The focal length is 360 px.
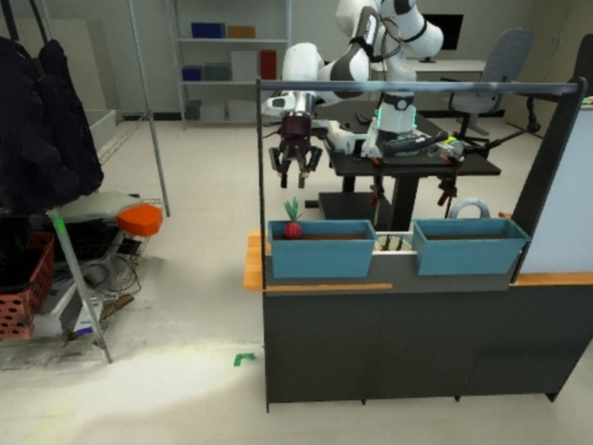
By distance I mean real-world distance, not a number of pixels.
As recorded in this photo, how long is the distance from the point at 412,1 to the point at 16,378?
6.116 ft

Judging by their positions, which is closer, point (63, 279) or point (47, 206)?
point (47, 206)

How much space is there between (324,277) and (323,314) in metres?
0.140

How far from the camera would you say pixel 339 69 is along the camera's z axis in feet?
2.755

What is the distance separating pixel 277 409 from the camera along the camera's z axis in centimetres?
126.4

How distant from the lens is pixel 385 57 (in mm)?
919

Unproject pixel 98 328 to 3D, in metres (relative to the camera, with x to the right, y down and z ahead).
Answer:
(-0.720, 0.385, 1.312)

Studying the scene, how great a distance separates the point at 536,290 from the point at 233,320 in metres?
1.156

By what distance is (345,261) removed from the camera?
0.887m

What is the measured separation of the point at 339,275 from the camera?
914 mm

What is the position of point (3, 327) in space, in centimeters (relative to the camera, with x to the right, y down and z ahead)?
(-100.3, 35.8, 123.4)

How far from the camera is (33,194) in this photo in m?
0.964

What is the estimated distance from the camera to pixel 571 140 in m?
0.824

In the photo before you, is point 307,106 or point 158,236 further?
point 158,236

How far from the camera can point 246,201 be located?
2.623 metres

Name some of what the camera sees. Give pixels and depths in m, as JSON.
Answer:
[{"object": "faucet spout", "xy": [452, 215], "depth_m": 0.956}, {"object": "red radish", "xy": [295, 230], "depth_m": 0.884}, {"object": "teal planter", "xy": [483, 243], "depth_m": 0.871}]

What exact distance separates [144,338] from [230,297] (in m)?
0.415
